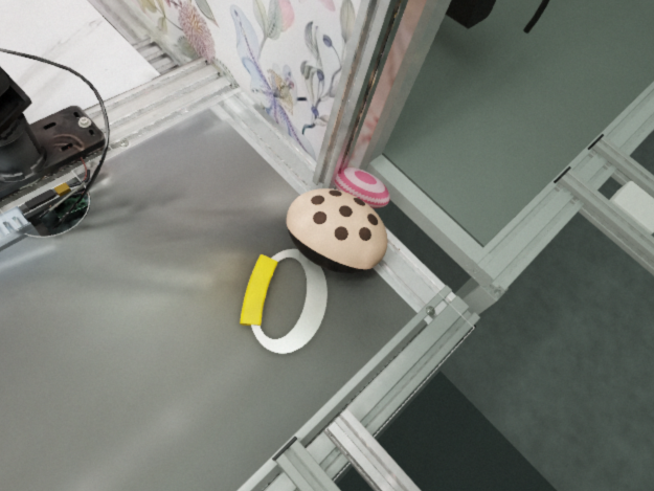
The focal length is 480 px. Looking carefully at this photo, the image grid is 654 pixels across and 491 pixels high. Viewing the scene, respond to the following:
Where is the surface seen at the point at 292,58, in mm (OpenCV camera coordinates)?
(-43, -233, 601)

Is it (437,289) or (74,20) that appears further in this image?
(74,20)

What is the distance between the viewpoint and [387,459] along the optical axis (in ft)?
1.63

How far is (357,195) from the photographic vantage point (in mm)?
636

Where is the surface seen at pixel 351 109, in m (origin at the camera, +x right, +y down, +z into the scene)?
(0.026, -0.148, 0.525)

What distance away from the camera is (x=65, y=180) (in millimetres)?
606

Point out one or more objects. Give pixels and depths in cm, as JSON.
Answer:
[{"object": "spotted dome", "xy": [327, 240], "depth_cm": 55.9}]

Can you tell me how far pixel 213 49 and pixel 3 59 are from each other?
28.9 cm

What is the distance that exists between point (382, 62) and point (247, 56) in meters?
0.26

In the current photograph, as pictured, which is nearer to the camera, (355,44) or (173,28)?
(355,44)

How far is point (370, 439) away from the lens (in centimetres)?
50.2

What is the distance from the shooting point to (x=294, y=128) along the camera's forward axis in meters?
0.68

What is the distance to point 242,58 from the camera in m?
0.68

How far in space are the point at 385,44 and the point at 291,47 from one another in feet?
0.55

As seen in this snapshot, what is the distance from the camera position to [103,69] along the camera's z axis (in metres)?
0.70

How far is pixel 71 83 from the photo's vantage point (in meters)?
0.68

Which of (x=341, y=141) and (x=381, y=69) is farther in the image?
(x=341, y=141)

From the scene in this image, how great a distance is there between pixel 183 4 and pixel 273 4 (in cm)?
22.1
